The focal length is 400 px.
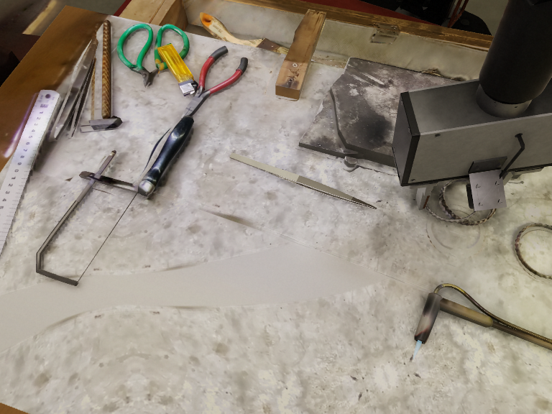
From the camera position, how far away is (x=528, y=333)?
0.40 m

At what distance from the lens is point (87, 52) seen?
0.58m

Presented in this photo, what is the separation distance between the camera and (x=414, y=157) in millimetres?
327

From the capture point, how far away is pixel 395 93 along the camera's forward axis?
1.704 feet

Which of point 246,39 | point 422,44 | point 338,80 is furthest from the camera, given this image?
point 246,39

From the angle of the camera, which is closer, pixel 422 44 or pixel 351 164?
pixel 351 164

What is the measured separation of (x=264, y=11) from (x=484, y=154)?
531mm

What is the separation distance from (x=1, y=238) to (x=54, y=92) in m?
0.21

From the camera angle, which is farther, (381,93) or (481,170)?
(381,93)

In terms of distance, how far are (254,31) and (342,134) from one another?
40.6 centimetres

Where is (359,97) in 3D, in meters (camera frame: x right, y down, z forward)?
(0.108, -0.142, 0.516)

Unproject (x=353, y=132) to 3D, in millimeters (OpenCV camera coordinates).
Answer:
(95, -92, 492)

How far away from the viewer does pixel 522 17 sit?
0.733ft

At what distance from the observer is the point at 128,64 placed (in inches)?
22.19

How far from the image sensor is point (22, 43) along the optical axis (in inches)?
65.19

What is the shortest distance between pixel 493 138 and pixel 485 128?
0.02 m

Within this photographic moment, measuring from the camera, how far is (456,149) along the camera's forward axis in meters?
0.32

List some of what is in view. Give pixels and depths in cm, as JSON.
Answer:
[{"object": "hammer", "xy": [106, 98], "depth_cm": 53.2}, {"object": "metal ruler", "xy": [34, 131], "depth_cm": 51.5}, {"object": "metal blowtorch", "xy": [433, 299], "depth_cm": 40.8}, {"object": "steel files", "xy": [83, 63], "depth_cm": 56.9}, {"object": "metal tweezers", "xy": [293, 177], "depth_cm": 48.2}]
